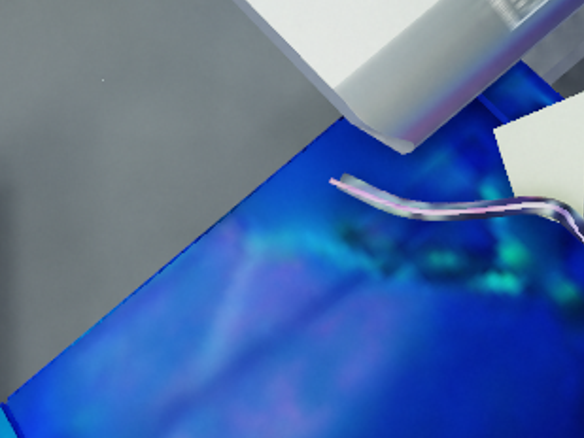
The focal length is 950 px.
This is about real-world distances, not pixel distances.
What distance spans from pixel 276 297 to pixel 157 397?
0.08 metres

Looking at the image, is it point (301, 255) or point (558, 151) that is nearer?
point (558, 151)

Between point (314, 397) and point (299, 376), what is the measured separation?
0.01 meters

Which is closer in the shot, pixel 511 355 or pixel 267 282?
pixel 511 355

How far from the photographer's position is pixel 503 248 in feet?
1.62

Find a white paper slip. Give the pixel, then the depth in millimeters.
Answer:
(556,138), 485 millimeters

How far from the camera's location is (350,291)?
510 millimetres

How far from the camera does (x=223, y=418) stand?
1.662 feet

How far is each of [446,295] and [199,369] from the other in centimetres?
14.0

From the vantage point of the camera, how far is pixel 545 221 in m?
0.49

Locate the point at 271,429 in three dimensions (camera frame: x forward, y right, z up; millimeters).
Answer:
(497, -11, -109)

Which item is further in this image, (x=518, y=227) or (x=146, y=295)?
(x=146, y=295)

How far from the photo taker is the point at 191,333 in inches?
20.82

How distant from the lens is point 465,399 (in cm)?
47.4

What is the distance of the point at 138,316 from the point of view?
1.778 ft

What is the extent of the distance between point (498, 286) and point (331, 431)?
11.3cm

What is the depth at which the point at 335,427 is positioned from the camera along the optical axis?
0.49 m

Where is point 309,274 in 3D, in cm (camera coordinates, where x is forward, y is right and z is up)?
(52.1, 0.9, -3.0)
